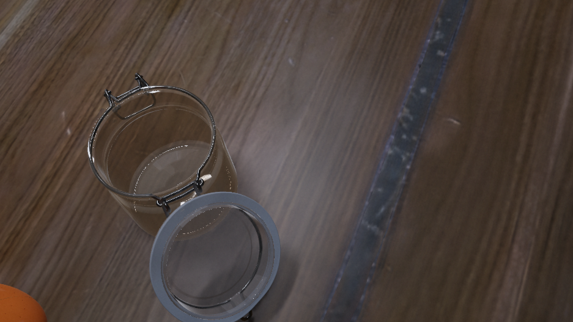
The clear container near (x=151, y=170) is how far from the camera?
Around 42.7 cm
How much distance separates the camera from point (x=435, y=99)?
Around 43.5 cm
Please tell me the depth of point (x=339, y=21) as seen from the camera.
Around 48.0 cm
